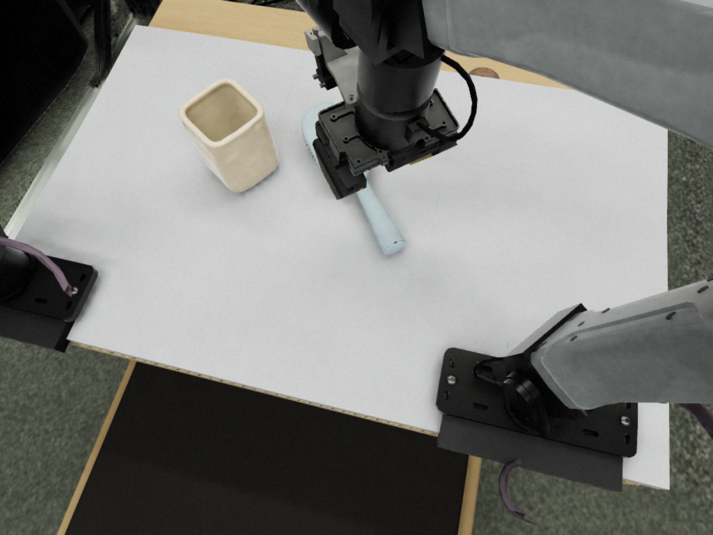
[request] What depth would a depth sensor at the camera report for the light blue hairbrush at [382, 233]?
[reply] It's about 22.5 in away.
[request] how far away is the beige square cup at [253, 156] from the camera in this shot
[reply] The beige square cup at [253, 156] sits about 23.0 in away.
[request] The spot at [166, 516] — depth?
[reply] Roughly 27.2 in.
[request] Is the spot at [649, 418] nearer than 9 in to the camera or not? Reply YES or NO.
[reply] NO
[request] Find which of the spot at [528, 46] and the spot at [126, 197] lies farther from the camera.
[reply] The spot at [126, 197] is further away.
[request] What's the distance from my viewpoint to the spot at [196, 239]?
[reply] It's about 24.0 in away.
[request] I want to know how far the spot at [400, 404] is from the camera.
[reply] Roughly 20.5 in from the viewpoint.
